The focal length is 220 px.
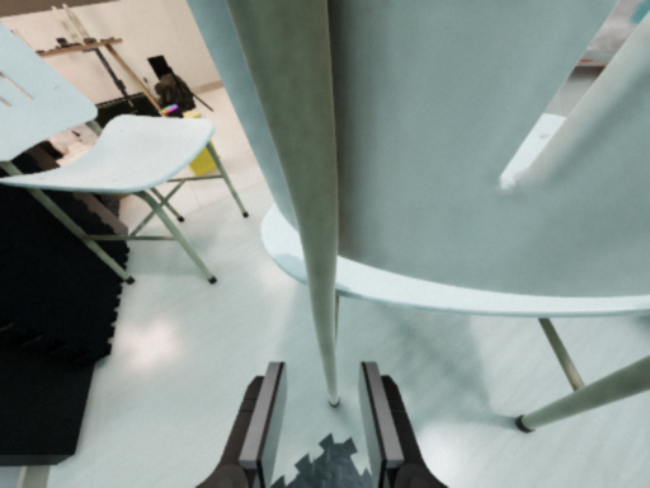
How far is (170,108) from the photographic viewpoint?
4.183 feet

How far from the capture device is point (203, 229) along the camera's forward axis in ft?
3.419

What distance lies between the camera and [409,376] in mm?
523

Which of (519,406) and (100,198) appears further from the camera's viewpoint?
(100,198)

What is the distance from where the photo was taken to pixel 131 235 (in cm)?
69.6

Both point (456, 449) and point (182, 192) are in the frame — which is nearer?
point (456, 449)

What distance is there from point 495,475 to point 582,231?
0.575m

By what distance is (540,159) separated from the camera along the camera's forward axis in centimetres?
6.8

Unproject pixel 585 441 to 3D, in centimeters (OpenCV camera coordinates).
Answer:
(48.7, 36.9, 41.4)

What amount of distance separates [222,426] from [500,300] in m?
0.622

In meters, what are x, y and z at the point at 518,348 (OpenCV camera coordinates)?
(0.464, 0.251, 0.531)

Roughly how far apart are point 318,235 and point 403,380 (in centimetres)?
56.0

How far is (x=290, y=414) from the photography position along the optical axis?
50.6 cm

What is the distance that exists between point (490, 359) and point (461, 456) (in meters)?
0.214

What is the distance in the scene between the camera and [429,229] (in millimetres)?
100

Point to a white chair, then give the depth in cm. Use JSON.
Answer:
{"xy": [122, 165], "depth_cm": 67.2}

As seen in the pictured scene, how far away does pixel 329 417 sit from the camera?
1.616 feet
